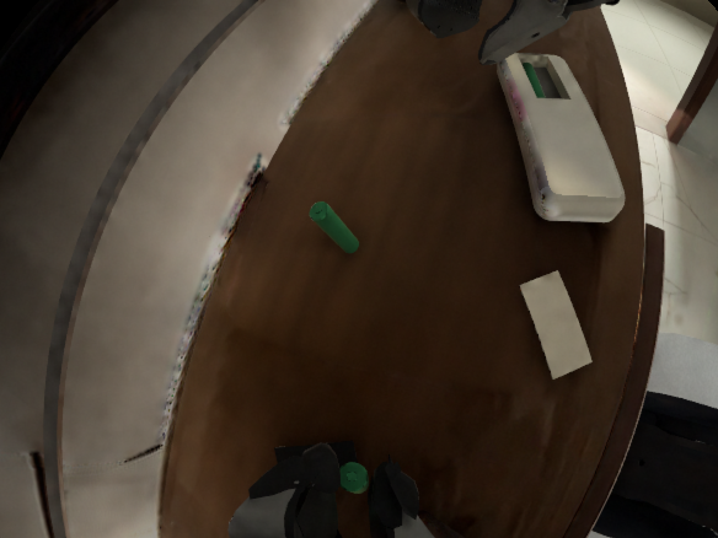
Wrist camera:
Relative to my fingers, the white air conditioner remote at [558, 154] is on my right.
Measured along the approach axis, the fingertips are short of the white air conditioner remote at [558, 154] by 77 millimetres.
